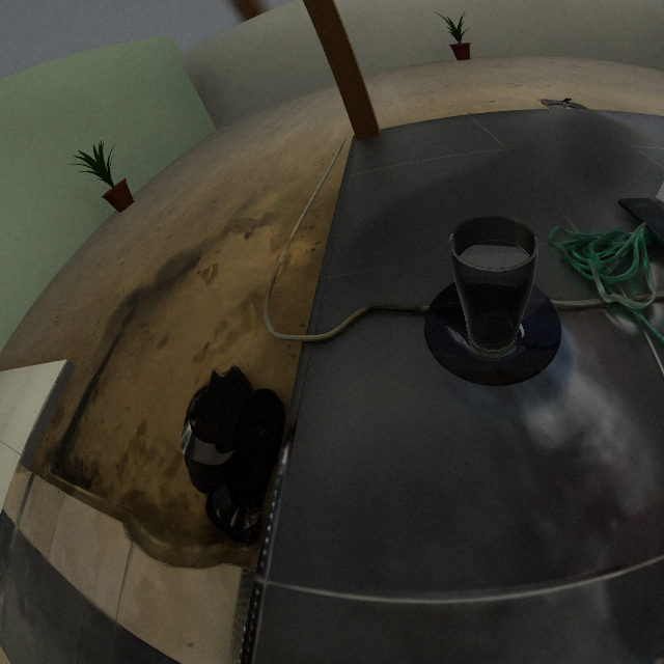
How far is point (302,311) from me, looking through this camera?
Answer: ~69.1 cm.
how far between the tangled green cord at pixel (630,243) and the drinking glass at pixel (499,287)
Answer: ~30.1 cm.
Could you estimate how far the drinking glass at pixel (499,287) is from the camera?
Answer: ~21.6 cm.
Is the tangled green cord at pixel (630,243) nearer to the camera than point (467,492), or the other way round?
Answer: Point (467,492).
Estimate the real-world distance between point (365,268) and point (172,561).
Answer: ~57.5 cm.
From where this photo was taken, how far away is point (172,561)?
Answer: ~39.8 cm.
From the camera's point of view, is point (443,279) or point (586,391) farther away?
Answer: Point (443,279).
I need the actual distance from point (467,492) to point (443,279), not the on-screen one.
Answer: ~26.7 cm.
